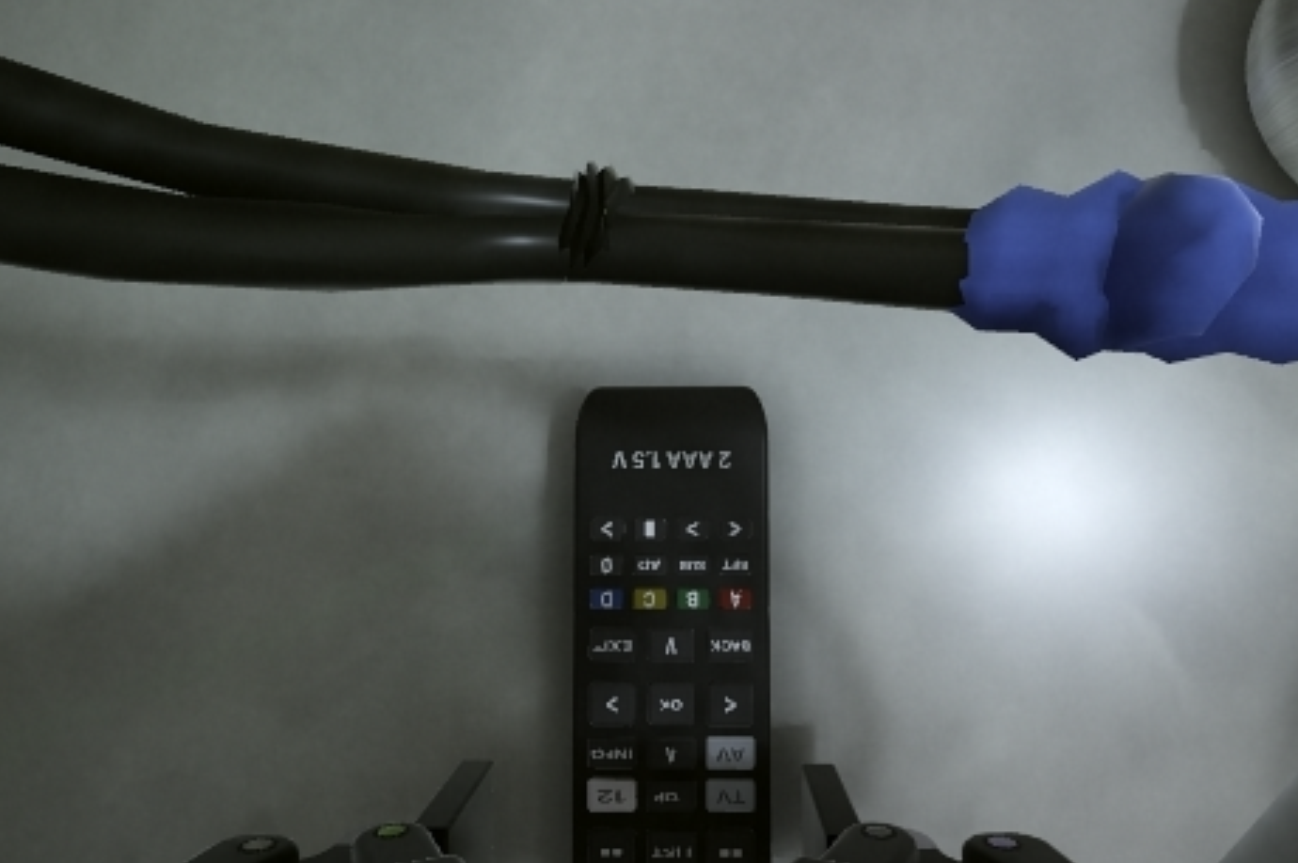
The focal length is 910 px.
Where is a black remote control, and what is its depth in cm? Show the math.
Pixel: (661, 602)
Endpoints: (573, 658), (770, 658)
Apparent size = 770 - 573 = 197 px
True size ≈ 4.1 cm
Depth = focal length × true size / apparent size = 910 × 4.1 / 197 = 18.9 cm
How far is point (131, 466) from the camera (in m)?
0.217
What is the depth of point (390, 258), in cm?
6.9
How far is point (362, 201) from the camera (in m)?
0.069
